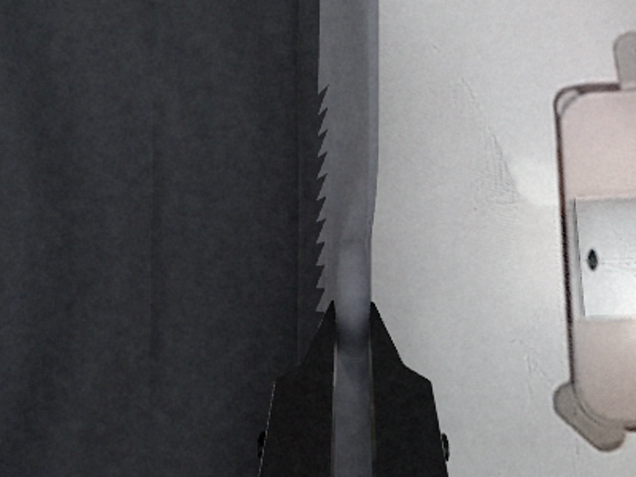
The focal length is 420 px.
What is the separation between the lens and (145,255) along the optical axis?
240 millimetres

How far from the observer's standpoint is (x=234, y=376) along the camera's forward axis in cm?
21.9

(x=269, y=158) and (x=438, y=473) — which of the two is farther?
(x=269, y=158)

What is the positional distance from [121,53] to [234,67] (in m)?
0.069

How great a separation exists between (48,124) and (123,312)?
0.375 ft

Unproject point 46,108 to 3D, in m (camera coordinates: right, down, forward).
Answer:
(-0.152, -0.073, 0.252)

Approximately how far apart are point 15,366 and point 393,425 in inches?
9.56

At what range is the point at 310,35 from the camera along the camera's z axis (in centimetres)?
19.9

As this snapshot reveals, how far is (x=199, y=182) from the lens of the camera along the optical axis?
0.232 meters

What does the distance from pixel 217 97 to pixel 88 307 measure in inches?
5.30

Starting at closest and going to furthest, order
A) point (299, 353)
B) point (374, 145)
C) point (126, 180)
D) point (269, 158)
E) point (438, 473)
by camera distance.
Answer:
point (438, 473) < point (374, 145) < point (299, 353) < point (269, 158) < point (126, 180)

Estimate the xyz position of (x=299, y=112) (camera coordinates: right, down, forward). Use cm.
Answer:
(-0.9, -6.2, 21.1)

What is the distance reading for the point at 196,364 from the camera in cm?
22.6

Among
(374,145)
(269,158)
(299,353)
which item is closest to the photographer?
(374,145)

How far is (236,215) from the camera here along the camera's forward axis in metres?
0.225

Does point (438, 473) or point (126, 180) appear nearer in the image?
point (438, 473)

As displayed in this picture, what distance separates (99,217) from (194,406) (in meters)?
0.116

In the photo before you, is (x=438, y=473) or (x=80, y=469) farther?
(x=80, y=469)

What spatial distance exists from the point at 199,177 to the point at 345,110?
105 millimetres

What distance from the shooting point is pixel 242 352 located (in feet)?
0.715

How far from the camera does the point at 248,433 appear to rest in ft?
0.699

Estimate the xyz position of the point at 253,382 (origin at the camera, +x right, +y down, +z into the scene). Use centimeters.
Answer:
(-3.2, 7.2, 21.4)

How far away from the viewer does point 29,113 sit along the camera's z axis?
25.2 centimetres
